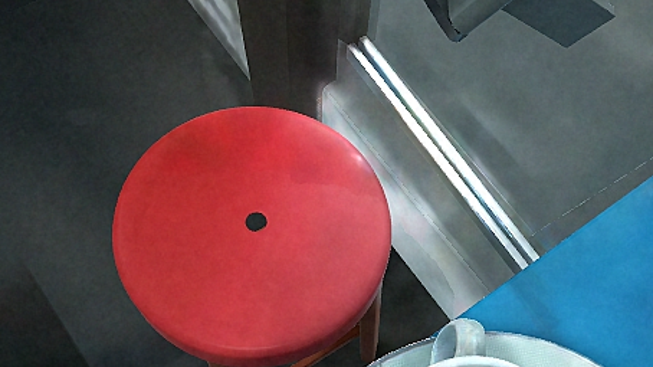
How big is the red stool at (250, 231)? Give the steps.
Actual span ≈ 28.8 cm
Opposite edges: (180, 125), (330, 353)
Span in the image = √((330 - 180)² + (353 - 125)²) = 273 px
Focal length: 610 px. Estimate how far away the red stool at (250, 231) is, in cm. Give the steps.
Depth = focal length × actual span / span in the image = 610 × 28.8 / 273 = 64.4 cm
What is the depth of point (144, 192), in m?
0.615
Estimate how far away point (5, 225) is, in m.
1.029
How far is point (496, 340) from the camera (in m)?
0.324
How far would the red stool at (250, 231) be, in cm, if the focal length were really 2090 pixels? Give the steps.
Depth = focal length × actual span / span in the image = 2090 × 28.8 / 273 = 220.5 cm
